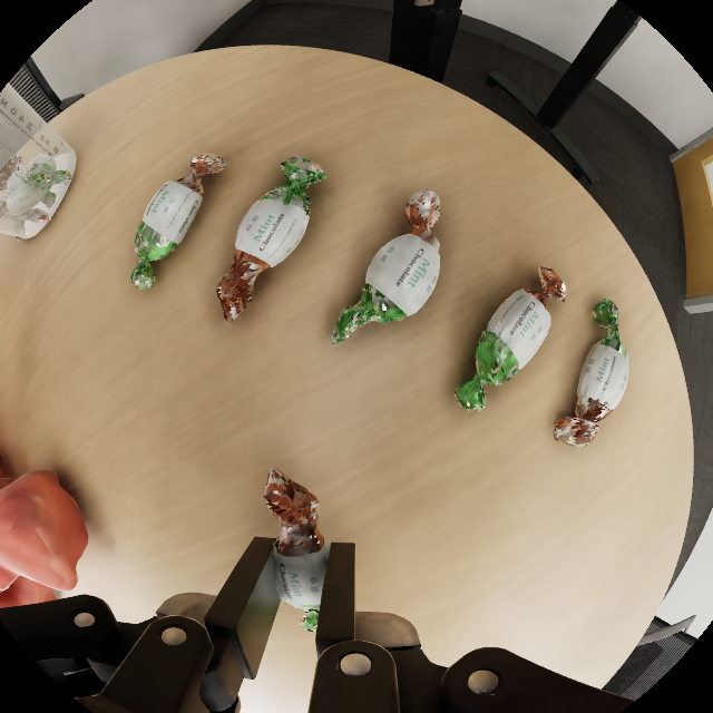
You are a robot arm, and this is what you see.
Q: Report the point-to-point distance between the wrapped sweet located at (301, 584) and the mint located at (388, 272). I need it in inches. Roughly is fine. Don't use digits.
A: Four inches.
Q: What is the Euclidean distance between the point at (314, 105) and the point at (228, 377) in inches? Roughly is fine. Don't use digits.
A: Five inches.
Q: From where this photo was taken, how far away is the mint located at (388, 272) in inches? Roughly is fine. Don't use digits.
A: Three inches.
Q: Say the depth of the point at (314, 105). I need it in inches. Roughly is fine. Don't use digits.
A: Four inches.
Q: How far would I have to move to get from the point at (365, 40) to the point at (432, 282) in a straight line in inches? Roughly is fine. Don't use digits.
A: Sixty-two inches.
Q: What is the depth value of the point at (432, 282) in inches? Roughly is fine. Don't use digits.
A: Four inches.
